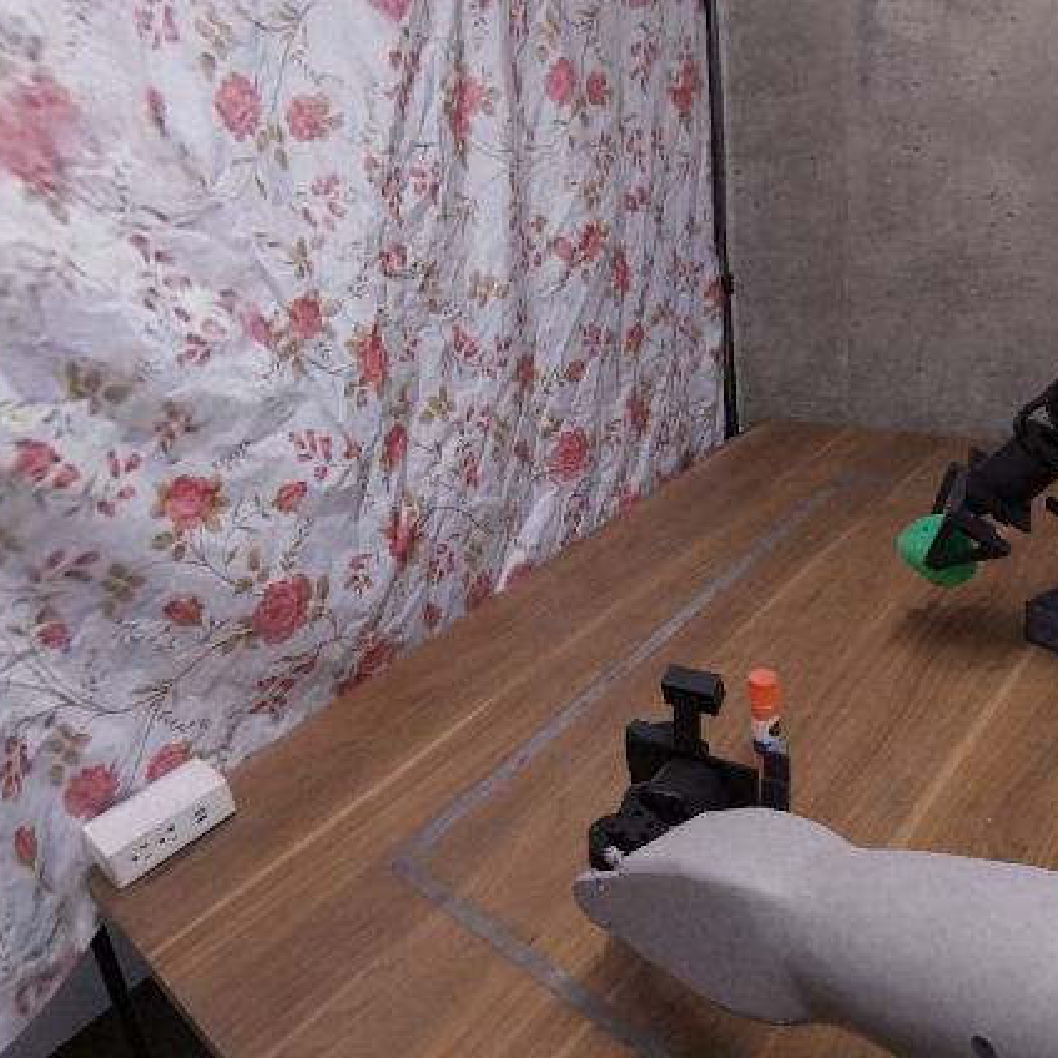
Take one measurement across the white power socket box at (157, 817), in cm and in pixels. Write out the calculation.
Physical span ≈ 7.9 cm
Endpoints: (140, 791), (180, 850)
Span in pixels = √((180 − 140)² + (850 − 791)²) = 71 px
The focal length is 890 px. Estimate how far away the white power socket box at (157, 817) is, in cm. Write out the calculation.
Depth = focal length × physical span ÷ span in pixels = 890 × 7.9 ÷ 71 = 99.0 cm
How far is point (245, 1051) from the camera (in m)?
0.71
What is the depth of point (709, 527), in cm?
140.9
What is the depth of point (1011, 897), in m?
0.40
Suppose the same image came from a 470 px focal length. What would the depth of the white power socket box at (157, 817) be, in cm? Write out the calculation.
Depth = focal length × physical span ÷ span in pixels = 470 × 7.9 ÷ 71 = 52.3 cm
